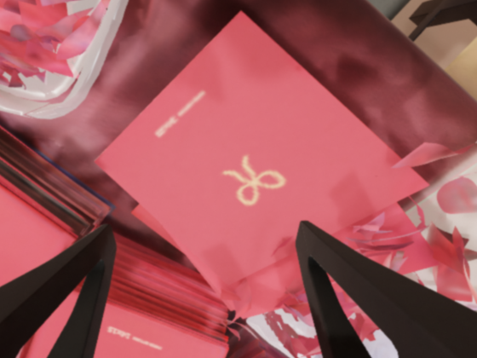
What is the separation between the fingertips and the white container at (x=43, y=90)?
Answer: 0.186 metres.
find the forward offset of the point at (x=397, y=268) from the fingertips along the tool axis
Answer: 0.027 metres.
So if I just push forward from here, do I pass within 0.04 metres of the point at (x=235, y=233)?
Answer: Nope.
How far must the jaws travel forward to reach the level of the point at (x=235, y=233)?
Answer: 0.050 metres.
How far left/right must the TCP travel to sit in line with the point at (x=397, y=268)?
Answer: Right by 0.122 metres.
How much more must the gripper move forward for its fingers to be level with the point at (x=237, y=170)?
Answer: 0.065 metres.
